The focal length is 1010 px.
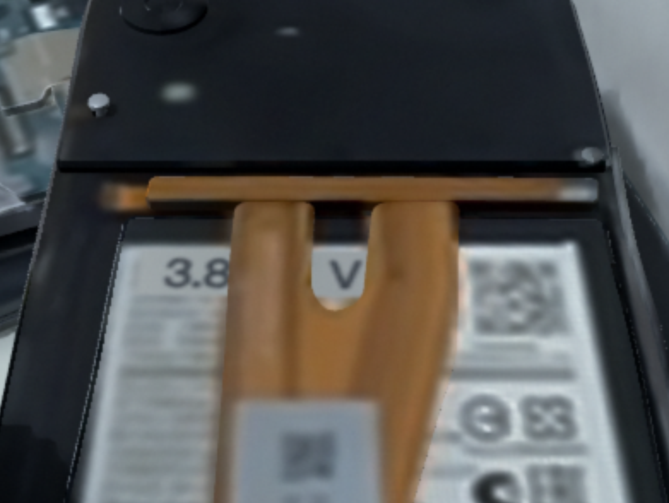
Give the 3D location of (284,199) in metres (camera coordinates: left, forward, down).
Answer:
(0.006, 0.123, -0.006)

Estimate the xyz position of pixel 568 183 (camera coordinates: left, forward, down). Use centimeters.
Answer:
(-2.9, 12.6, -0.8)

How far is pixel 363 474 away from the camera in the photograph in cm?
10.1

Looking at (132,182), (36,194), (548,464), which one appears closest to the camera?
(548,464)

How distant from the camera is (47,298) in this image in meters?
0.116

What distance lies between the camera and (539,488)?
0.101m

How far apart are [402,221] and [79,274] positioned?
39mm

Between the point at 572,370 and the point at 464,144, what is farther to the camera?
the point at 464,144

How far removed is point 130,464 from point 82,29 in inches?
2.73

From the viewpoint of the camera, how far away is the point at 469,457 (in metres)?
0.103

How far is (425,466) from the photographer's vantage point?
0.335 feet

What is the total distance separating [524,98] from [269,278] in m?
0.045

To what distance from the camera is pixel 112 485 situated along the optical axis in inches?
3.95

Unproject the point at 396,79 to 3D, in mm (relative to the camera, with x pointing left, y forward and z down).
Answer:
(-8, 138, -23)

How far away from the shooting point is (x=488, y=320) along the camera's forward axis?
0.113 meters

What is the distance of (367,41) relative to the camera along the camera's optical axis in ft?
0.467

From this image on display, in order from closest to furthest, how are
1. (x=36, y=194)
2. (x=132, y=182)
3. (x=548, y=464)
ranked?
(x=548, y=464)
(x=132, y=182)
(x=36, y=194)

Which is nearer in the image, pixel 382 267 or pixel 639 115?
pixel 382 267

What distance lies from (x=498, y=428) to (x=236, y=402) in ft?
0.090

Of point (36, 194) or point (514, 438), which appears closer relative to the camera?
point (514, 438)

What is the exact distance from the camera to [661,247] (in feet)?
0.544

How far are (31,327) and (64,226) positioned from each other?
0.015 metres
